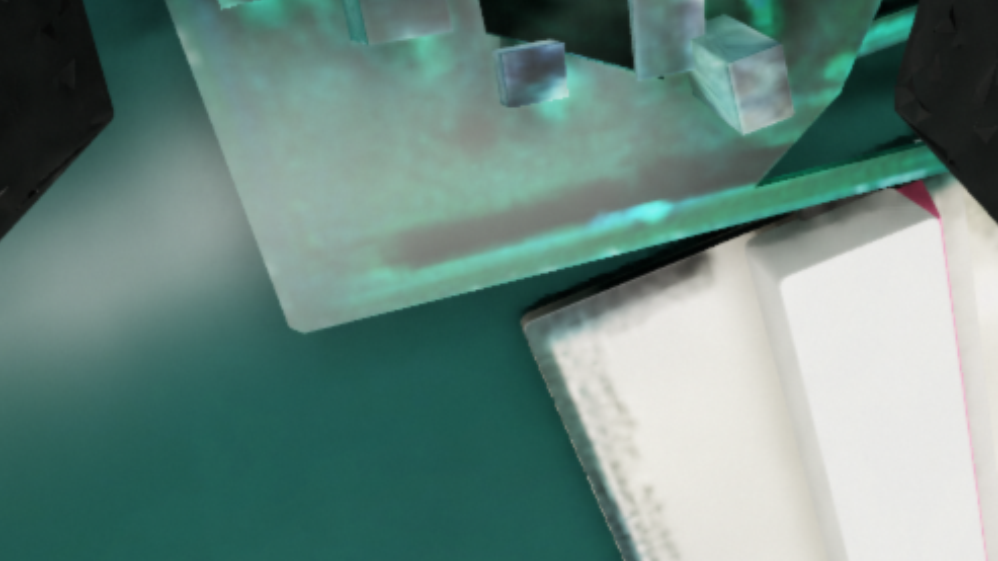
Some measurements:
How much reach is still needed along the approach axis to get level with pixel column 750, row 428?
1.6 cm
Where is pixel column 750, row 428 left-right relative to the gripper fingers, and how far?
right 4.6 cm
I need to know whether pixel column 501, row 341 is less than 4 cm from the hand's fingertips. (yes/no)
no
